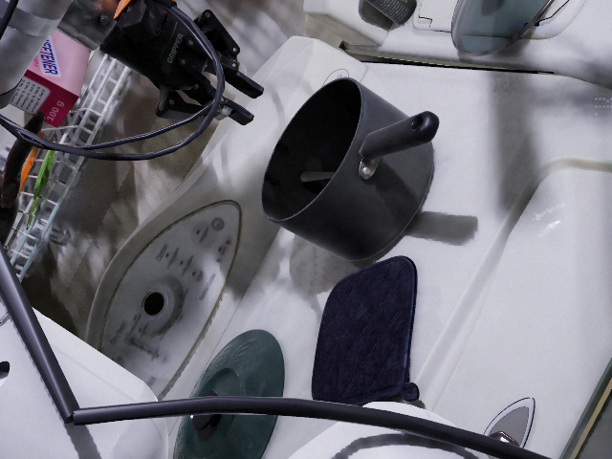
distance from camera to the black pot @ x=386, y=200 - 37.4 inches
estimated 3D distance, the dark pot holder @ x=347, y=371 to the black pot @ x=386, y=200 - 7.3 inches
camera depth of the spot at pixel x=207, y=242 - 48.8 inches
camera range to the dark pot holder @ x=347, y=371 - 36.9 inches
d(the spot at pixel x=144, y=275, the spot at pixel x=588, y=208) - 25.5 inches
